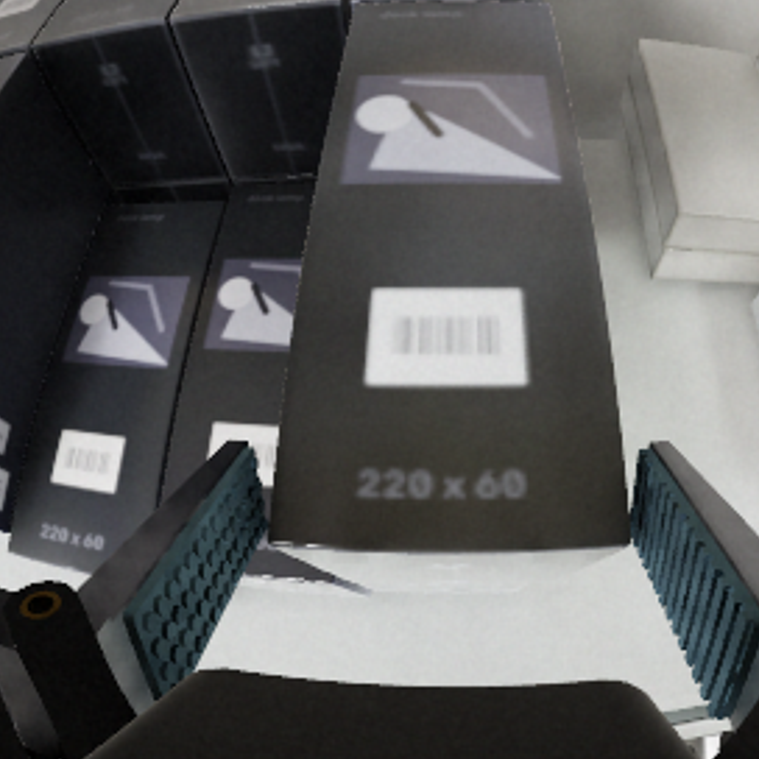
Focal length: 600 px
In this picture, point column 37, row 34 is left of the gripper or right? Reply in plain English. Going by the photo, left.
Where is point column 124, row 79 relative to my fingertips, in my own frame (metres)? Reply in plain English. Should be 0.149 m left, 0.119 m up and 0.117 m forward.
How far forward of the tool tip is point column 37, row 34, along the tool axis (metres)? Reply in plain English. 0.103 m in the pointing direction.
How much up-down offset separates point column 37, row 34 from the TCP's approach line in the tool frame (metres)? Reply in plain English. 0.145 m up relative to the gripper axis.
